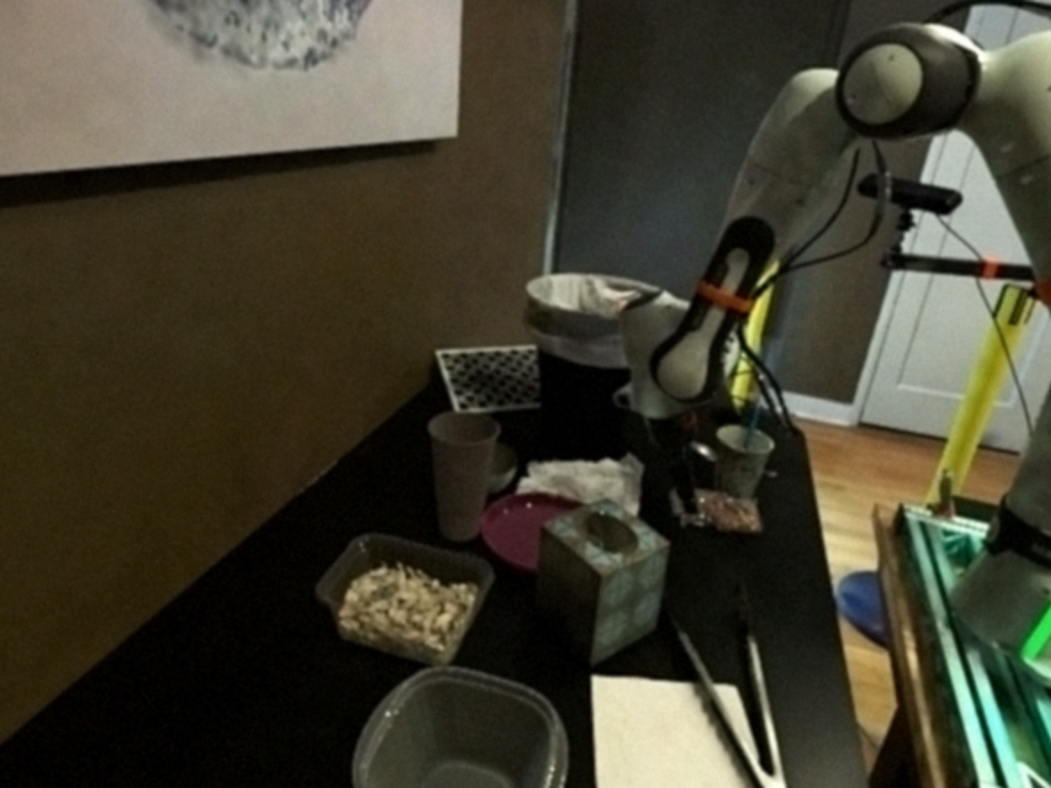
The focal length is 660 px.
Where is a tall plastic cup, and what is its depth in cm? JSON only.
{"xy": [461, 492], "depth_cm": 91.2}
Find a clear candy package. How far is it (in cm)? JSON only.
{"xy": [725, 517], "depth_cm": 104.1}
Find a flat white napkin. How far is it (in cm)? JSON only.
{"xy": [662, 753], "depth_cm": 66.9}
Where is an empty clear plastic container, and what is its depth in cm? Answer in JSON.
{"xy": [504, 738], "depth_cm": 63.5}
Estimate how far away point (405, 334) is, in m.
1.31
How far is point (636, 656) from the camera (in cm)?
78.6
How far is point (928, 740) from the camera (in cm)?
64.9
